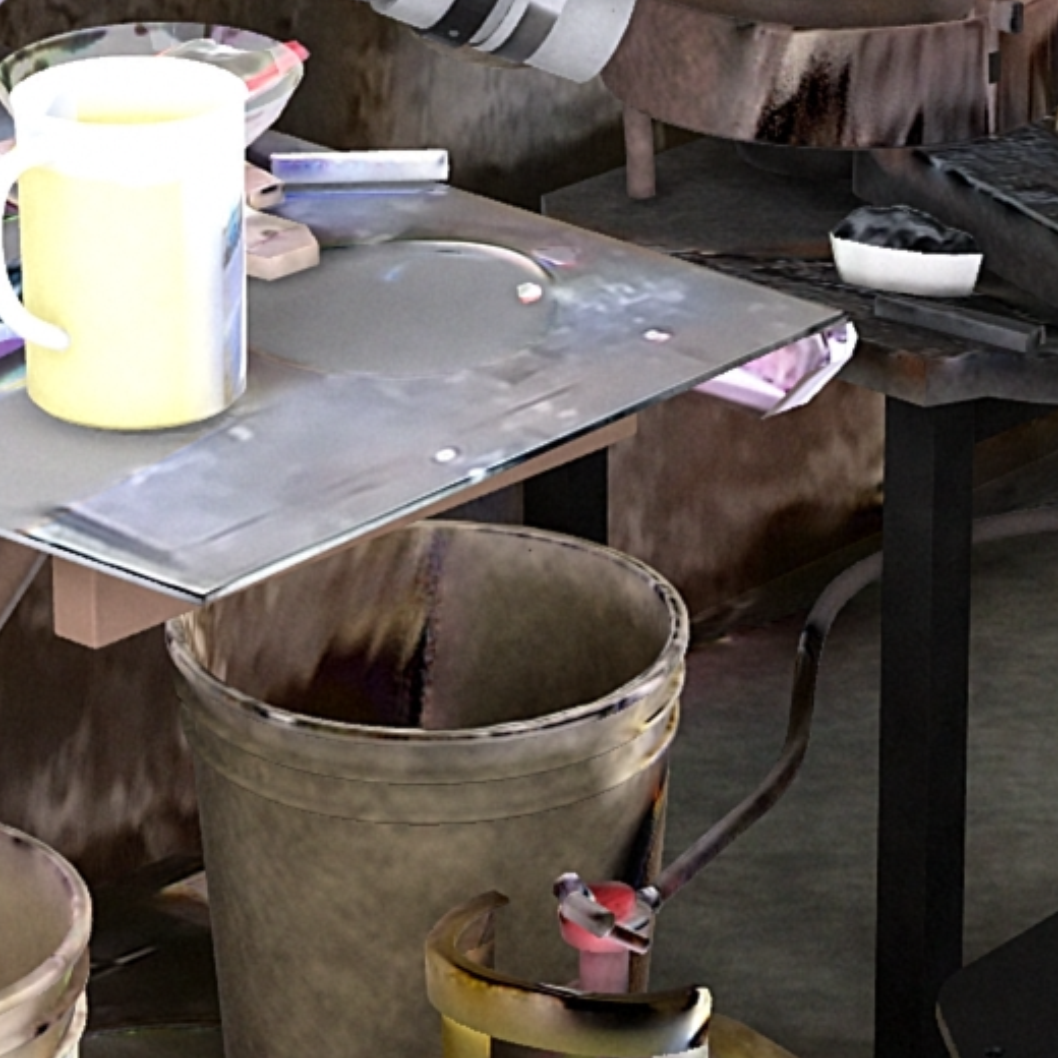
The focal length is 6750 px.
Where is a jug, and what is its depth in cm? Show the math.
Pixel: (145, 340)
Endpoints: (111, 428), (113, 57)
Size in the image = √((113 - 111)² + (428 - 57)²) = 371 px
Real size ≈ 19.0 cm
Distance from the camera = focal length × real size / size in the image = 6750 × 19.0 / 371 = 345.7 cm
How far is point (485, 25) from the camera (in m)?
3.32
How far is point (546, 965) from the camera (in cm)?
398.2
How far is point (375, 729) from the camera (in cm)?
390.2
